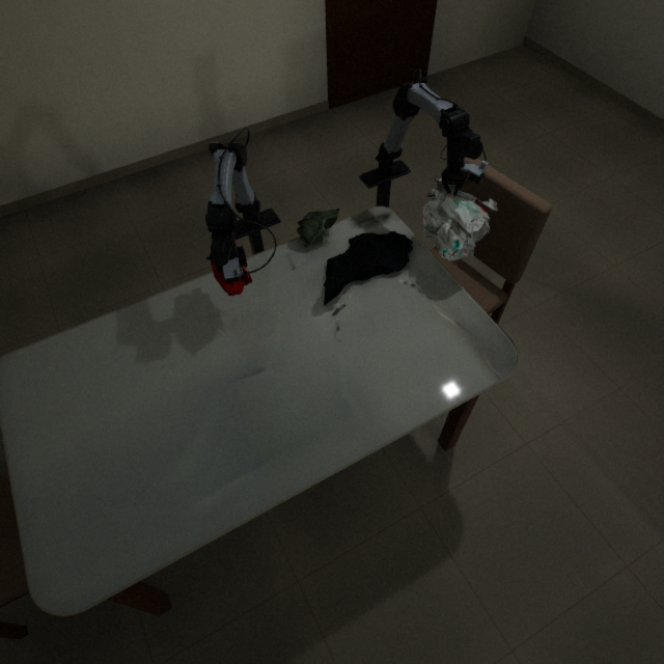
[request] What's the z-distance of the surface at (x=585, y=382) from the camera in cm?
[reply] 249 centimetres.
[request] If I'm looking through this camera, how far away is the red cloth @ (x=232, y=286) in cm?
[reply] 158 centimetres.
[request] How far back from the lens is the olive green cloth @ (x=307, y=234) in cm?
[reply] 192 centimetres.
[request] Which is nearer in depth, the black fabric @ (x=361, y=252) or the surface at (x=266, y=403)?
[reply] The surface at (x=266, y=403).
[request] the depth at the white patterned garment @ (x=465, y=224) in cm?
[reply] 168 centimetres.
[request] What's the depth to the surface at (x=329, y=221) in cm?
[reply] 193 centimetres.
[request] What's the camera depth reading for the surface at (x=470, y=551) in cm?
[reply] 205 centimetres.
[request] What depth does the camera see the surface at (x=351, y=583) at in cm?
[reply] 199 centimetres.
